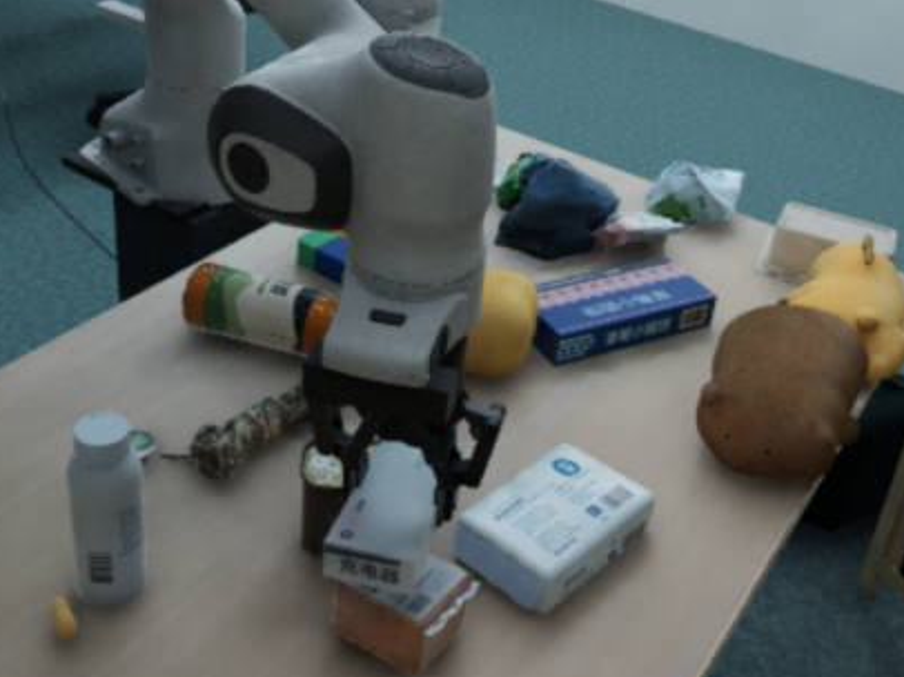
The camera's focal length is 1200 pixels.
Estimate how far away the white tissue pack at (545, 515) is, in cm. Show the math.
True size ≈ 10.6 cm
Endpoints: (514, 477), (593, 574)
Size in pixels = √((593 - 514)² + (574 - 477)²) = 125 px
Distance = focal length × true size / size in pixels = 1200 × 10.6 / 125 = 101.8 cm
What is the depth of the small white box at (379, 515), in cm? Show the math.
True size ≈ 6.5 cm
Endpoints: (347, 502), (433, 537)
Size in pixels = √((433 - 347)² + (537 - 502)²) = 93 px
Distance = focal length × true size / size in pixels = 1200 × 6.5 / 93 = 83.9 cm
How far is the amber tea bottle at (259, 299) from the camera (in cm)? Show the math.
True size ≈ 6.7 cm
Endpoints: (249, 341), (265, 276)
Size in pixels = √((265 - 249)² + (341 - 276)²) = 67 px
Distance = focal length × true size / size in pixels = 1200 × 6.7 / 67 = 120.0 cm
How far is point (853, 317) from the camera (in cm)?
130.2
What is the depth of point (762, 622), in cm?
200.1
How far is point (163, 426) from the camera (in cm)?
108.7
